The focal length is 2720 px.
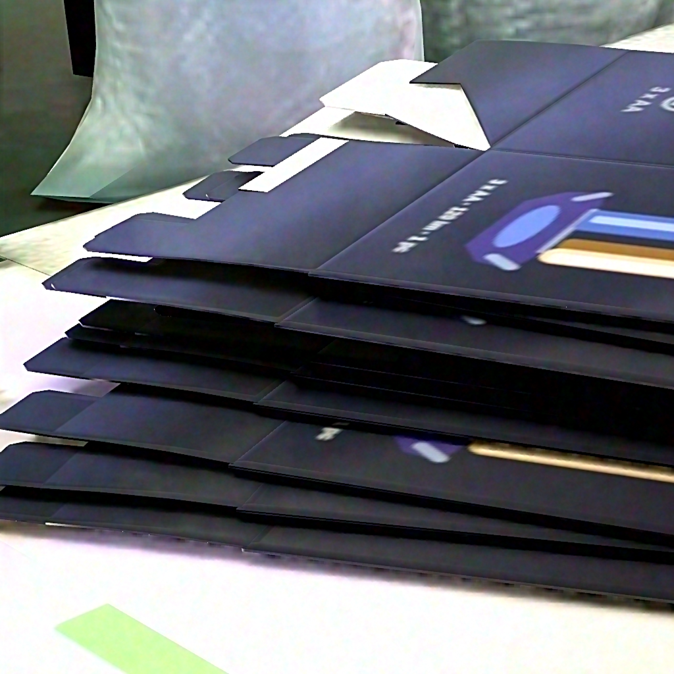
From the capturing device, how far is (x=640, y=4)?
78.0cm

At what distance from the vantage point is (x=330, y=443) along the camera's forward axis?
510 millimetres

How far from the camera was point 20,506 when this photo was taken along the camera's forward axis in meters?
0.510

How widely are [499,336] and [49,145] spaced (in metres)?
0.310

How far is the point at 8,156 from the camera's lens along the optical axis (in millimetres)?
783

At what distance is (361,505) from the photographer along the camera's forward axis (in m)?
0.491

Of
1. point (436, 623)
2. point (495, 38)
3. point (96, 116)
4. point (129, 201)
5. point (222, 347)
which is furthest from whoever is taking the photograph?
point (495, 38)

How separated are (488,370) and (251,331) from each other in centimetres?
5.4

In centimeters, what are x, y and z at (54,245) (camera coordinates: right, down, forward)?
(-6.7, -2.2, 65.0)

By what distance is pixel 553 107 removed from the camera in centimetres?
61.0

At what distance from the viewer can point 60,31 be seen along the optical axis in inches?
35.45

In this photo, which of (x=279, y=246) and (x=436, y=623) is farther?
(x=279, y=246)

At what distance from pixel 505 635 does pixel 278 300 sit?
0.340 ft

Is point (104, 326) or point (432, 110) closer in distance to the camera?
point (104, 326)

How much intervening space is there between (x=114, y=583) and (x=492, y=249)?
10.4cm

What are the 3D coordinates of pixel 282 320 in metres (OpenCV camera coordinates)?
(-0.011, -0.003, 0.523)

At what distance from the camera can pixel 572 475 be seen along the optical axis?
488 millimetres
